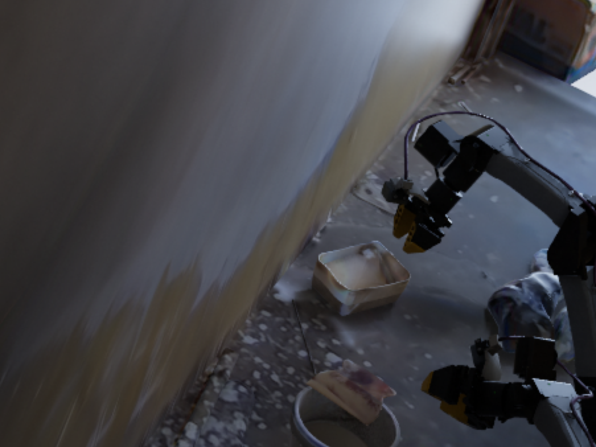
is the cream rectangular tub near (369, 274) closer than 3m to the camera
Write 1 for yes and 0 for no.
0
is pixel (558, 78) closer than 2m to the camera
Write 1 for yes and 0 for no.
0
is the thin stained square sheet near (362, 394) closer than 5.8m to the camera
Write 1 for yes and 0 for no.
1
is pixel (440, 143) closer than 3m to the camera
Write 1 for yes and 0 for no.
0
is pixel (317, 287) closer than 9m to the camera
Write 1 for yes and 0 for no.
1
